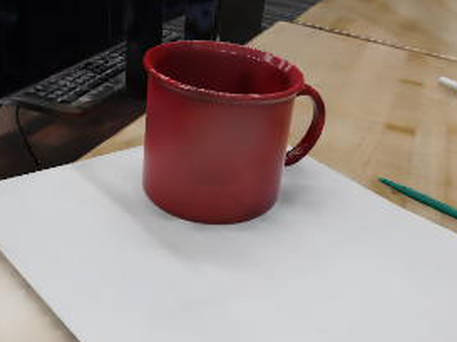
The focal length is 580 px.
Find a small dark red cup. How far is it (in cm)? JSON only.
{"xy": [246, 124], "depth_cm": 29.6}
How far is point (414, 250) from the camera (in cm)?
32.8
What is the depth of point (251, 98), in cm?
28.7
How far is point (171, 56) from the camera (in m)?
0.34
